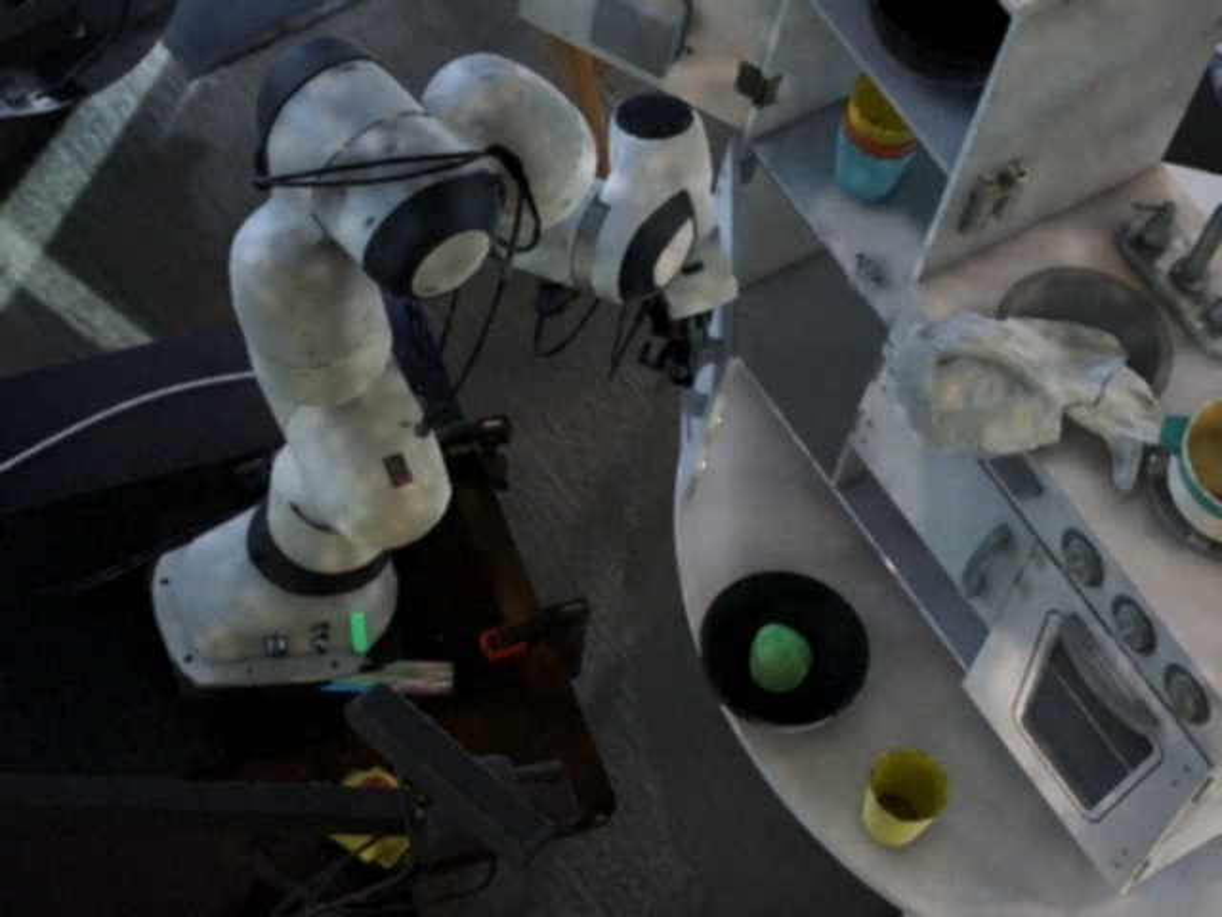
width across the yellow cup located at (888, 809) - 0.3 feet.
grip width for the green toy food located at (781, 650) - 0.2 feet.
